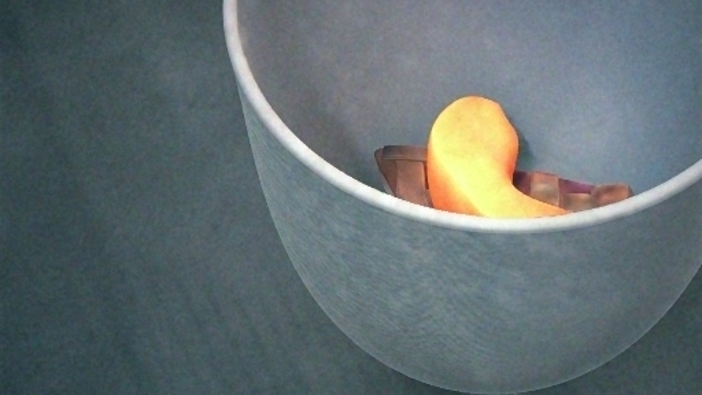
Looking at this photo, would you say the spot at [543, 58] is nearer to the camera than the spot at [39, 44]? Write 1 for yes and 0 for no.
1
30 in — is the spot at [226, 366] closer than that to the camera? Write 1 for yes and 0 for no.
1
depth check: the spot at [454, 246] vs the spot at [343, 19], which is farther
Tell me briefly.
The spot at [343, 19].
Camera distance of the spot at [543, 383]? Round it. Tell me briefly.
The spot at [543, 383] sits about 18 in away.
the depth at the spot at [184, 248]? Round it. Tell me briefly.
The camera is 22 in from the spot at [184, 248].
